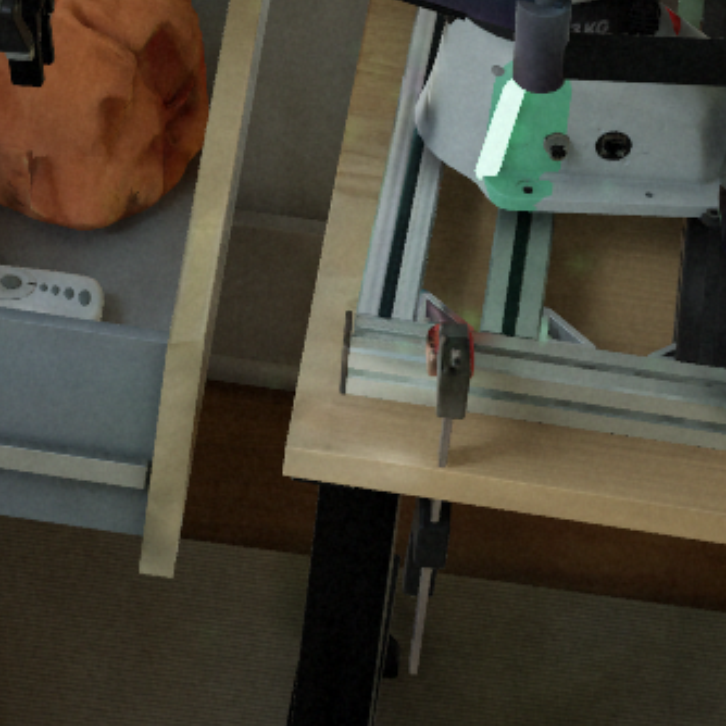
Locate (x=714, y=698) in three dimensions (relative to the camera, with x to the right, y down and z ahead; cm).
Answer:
(29.1, 27.9, 347.2)

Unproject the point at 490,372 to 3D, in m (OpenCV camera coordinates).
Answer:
(0.079, 0.006, 2.592)

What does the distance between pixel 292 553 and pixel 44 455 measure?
847 millimetres

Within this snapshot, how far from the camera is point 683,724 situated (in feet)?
11.30

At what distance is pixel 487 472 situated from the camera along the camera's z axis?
8.445 ft

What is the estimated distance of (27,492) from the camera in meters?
2.76

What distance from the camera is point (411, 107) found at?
2.80 meters

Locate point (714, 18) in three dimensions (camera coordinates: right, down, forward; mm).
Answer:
(246, -241, 2917)

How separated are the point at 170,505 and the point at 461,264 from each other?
248mm

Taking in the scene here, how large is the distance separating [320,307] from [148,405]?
0.13 meters

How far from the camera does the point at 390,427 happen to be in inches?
102.30

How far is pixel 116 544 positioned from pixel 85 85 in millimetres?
702

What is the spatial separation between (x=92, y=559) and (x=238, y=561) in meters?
0.12

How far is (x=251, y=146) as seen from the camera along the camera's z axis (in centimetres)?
360.1

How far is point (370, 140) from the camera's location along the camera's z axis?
9.283 feet

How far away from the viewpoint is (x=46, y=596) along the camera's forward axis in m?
3.48

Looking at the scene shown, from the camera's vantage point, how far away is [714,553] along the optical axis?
3621 mm
